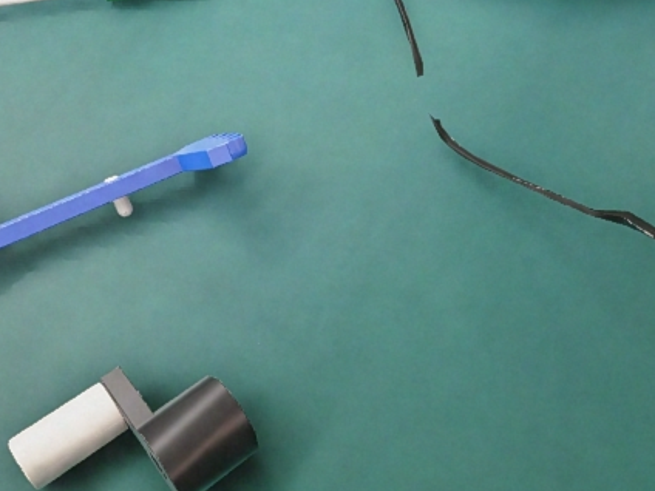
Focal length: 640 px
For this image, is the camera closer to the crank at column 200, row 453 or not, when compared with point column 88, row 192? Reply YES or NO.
YES
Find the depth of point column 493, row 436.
18.7 centimetres
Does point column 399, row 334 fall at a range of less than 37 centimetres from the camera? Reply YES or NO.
YES
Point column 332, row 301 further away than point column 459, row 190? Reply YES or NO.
NO
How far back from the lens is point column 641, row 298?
22.0 centimetres
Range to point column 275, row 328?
19.9 centimetres
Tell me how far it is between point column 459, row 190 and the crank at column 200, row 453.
13.6 centimetres
